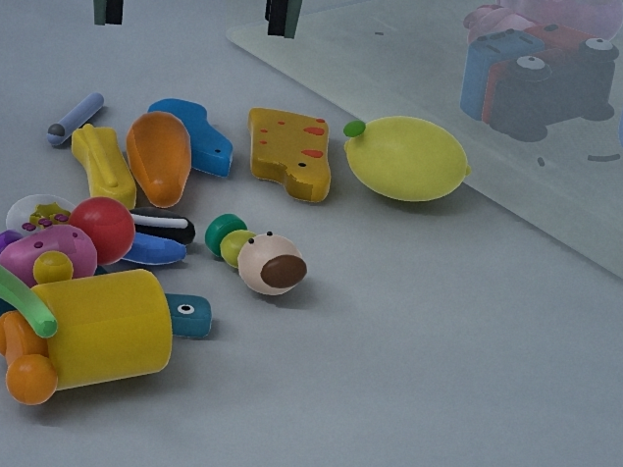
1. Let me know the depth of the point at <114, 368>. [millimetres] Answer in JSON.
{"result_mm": 635}
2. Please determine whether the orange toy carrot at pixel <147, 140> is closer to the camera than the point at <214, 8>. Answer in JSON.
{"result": true}
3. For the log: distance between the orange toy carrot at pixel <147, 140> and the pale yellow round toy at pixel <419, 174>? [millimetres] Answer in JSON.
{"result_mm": 131}
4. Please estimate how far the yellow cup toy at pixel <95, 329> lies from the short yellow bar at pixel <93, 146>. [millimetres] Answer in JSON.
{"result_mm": 183}
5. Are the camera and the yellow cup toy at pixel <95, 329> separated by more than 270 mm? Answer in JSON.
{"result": true}
